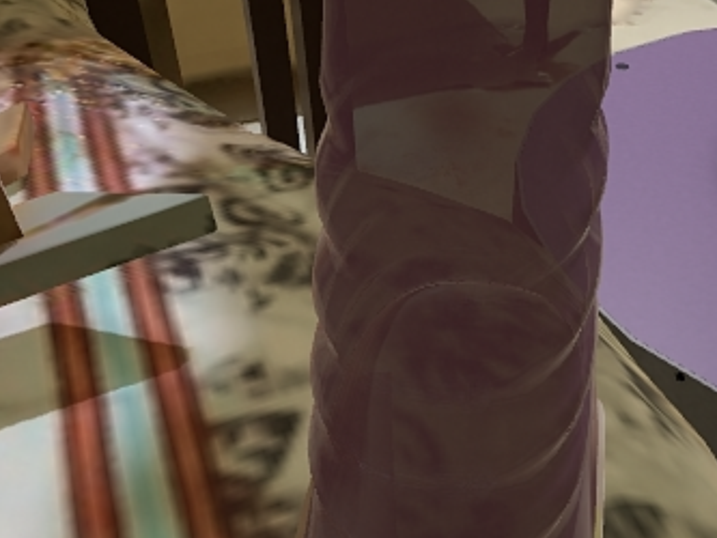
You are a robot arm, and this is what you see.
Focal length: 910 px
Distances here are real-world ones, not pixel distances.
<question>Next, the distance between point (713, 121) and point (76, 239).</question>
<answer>59.1 cm</answer>
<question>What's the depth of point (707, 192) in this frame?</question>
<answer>65.4 cm</answer>
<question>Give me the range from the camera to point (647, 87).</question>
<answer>78.2 cm</answer>
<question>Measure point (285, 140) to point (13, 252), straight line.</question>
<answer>74.4 cm</answer>
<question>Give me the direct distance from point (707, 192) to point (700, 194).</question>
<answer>0.6 cm</answer>
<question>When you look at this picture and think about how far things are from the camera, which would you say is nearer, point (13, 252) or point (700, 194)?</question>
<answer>point (13, 252)</answer>
